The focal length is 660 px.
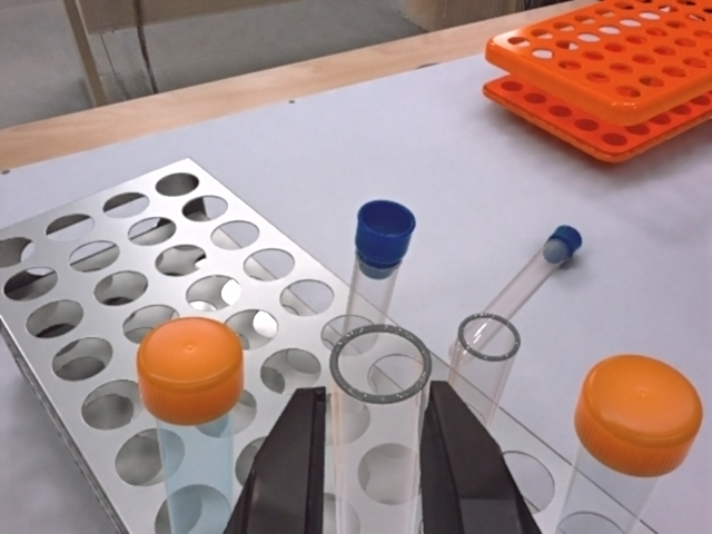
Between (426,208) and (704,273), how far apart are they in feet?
0.50

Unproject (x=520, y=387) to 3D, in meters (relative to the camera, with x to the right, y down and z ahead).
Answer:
(0.072, 0.053, 0.291)

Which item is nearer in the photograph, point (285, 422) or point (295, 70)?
point (285, 422)

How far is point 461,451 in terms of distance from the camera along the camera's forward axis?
88 millimetres

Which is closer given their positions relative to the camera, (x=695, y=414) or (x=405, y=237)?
(x=695, y=414)

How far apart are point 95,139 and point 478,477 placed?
0.48 m

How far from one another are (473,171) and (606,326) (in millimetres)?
144

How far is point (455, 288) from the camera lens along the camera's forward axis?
340 mm

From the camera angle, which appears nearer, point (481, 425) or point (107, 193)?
point (481, 425)

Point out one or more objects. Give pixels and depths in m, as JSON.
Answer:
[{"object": "orange plastic tube rack", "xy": [607, 117], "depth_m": 0.387}, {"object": "open clear tube", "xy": [381, 435], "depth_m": 0.096}, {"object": "blue capped clear tube", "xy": [363, 308], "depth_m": 0.196}]

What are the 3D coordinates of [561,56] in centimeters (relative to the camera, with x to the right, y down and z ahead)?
(13.4, -13.7, 42.8)

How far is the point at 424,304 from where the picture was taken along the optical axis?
33.2 centimetres

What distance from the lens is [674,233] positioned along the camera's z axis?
372 mm

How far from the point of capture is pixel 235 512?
0.08 metres

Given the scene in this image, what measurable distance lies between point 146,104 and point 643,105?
1.220 feet

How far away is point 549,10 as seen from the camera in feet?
2.25

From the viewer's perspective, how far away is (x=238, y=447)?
18.2 centimetres

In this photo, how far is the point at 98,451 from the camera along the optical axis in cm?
18.1
